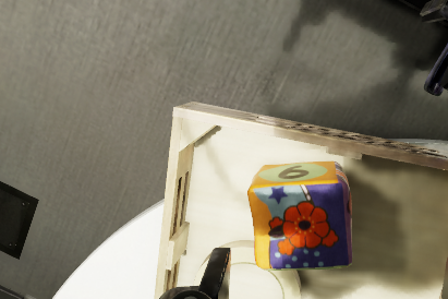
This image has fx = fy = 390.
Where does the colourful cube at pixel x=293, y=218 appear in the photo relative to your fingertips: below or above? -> In the photo, the colourful cube at pixel x=293, y=218 is above the fingertips.
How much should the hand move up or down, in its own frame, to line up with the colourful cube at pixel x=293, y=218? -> The up/down offset of the colourful cube at pixel x=293, y=218 from the tool axis, in the end effector's frame, is 3.3 cm down.
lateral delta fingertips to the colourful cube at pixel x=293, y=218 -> Roughly 0.9 cm to the left for the colourful cube at pixel x=293, y=218.
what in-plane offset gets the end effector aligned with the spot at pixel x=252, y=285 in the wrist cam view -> 4.8 cm to the left and 14.0 cm down to line up with the spot at pixel x=252, y=285.
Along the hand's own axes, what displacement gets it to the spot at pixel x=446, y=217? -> Using the gripper's own axes, the move from the fingertips to the spot at pixel x=446, y=217 is 14.4 cm to the right, 5.6 cm down and 20.6 cm forward.
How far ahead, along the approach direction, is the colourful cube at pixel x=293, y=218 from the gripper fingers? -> Still 14.0 cm.
